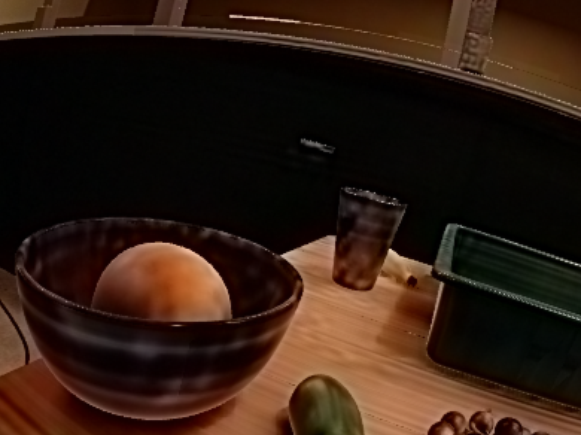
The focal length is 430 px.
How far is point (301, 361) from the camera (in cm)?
28.8
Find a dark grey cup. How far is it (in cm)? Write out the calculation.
Location: (365, 225)
Edges: (337, 232), (388, 249)
Span in the image = √((388 − 337)² + (249 − 232)²) = 54 px
Real span ≈ 5.7 cm
Distance from the camera = focal length × real span ÷ span in the image = 430 × 5.7 ÷ 54 = 45.4 cm
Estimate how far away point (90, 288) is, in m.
0.238
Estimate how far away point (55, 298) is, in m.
0.135
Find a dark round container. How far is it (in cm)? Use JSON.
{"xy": [48, 262], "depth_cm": 20.3}
